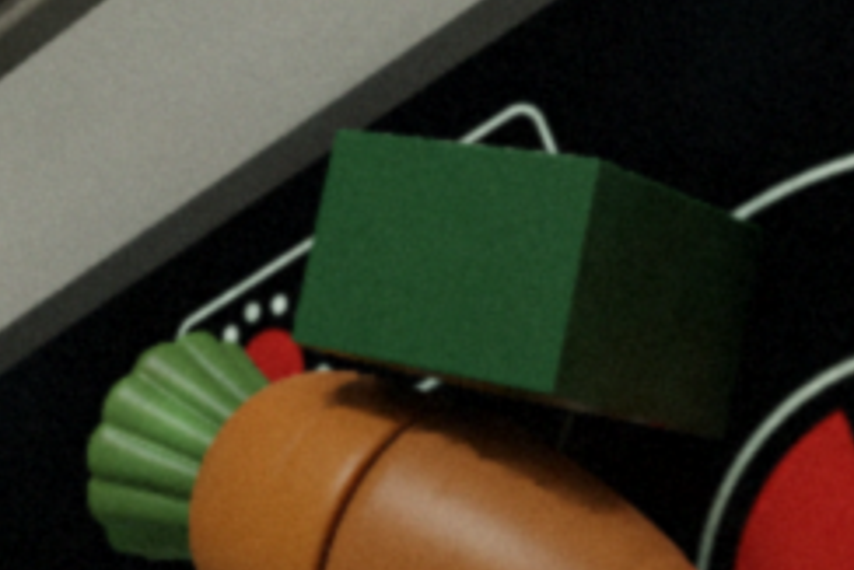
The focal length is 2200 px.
the green block located at (561, 323) size along longest axis: 5.3 cm
the green block located at (561, 323) span across: 2.7 cm
viewer distance to the green block located at (561, 323): 23.3 cm
the toy carrot located at (453, 522) distance to camera: 24.1 cm
